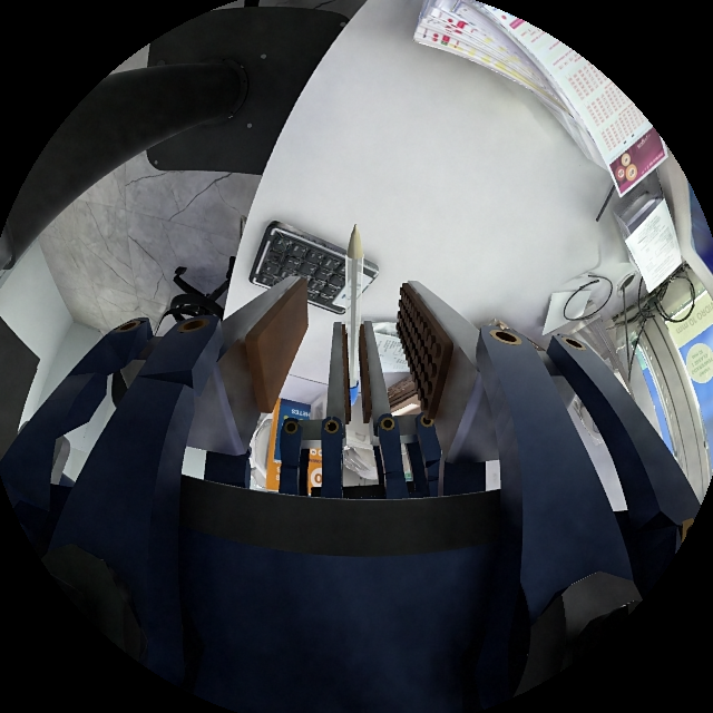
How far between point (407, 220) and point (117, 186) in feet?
5.009

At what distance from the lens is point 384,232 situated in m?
0.257

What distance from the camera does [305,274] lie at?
0.289 metres

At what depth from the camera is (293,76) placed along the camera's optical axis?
0.322 meters

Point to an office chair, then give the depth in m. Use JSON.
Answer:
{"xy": [199, 300], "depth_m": 1.152}

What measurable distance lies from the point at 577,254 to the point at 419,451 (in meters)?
0.347

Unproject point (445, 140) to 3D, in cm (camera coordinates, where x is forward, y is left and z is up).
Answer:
(16.3, -7.8, 19.0)

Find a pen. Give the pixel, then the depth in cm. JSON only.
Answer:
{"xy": [353, 289], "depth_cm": 11.7}

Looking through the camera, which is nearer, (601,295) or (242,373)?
(242,373)

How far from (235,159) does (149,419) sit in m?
0.780

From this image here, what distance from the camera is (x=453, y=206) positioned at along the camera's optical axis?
222 mm

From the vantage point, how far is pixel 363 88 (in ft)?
0.415

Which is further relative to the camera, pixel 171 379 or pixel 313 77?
pixel 313 77

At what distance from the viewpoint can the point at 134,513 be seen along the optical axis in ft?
0.034

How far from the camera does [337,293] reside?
0.320 meters

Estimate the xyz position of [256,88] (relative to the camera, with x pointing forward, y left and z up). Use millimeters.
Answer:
(336, 233, 625)

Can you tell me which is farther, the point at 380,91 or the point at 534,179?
the point at 534,179

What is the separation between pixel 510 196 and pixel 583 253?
15.7cm

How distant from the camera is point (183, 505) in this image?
0.016 meters
